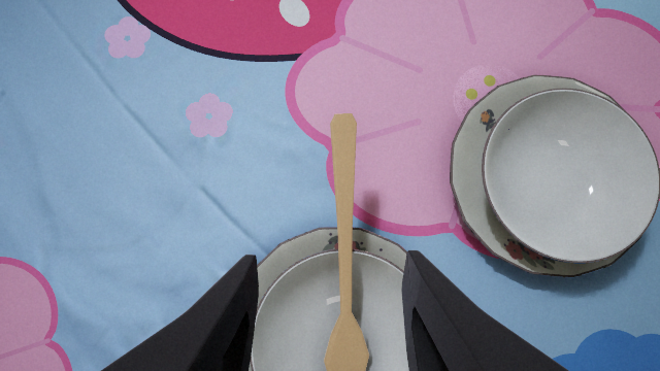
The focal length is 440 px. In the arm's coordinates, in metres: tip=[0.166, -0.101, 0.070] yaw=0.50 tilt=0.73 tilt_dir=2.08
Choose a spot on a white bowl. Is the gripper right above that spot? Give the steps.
White bowl: at (593, 202)
Going straight down, the gripper lands at: (329, 263)
Offset right in the image ≈ 0.147 m
Offset up in the image ≈ 0.037 m
Image right, in the arm's axes = (cos(yaw), sin(yaw)) = (cos(0.50), sin(0.50)) = (0.878, 0.479)
Image up, in the arm's axes = (-sin(yaw), cos(yaw)) = (-0.479, 0.878)
Move = offset right × image right + offset up × image up = 0.147 × (0.878, 0.479) + 0.037 × (-0.479, 0.878) = (0.111, 0.103) m
Goal = tip + move = (0.166, -0.101) + (0.111, 0.103) = (0.277, 0.002) m
Distance to move = √(0.111² + 0.103²) = 0.151 m
Lined up (within 0.02 m)? 0.151 ≥ 0.02, so no
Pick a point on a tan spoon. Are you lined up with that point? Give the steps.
Tan spoon: at (348, 334)
Going straight down, the gripper lands at: (329, 263)
Offset right in the image ≈ 0.010 m
Offset up in the image ≈ -0.035 m
Image right, in the arm's axes = (cos(yaw), sin(yaw)) = (cos(0.50), sin(0.50)) = (0.878, 0.479)
Image up, in the arm's axes = (-sin(yaw), cos(yaw)) = (-0.479, 0.878)
Move = offset right × image right + offset up × image up = 0.010 × (0.878, 0.479) + (-0.035) × (-0.479, 0.878) = (0.026, -0.026) m
Goal = tip + move = (0.166, -0.101) + (0.026, -0.026) = (0.192, -0.127) m
Distance to move = √(0.026² + (-0.026)²) = 0.037 m
Lined up (within 0.02 m)? 0.037 ≥ 0.02, so no
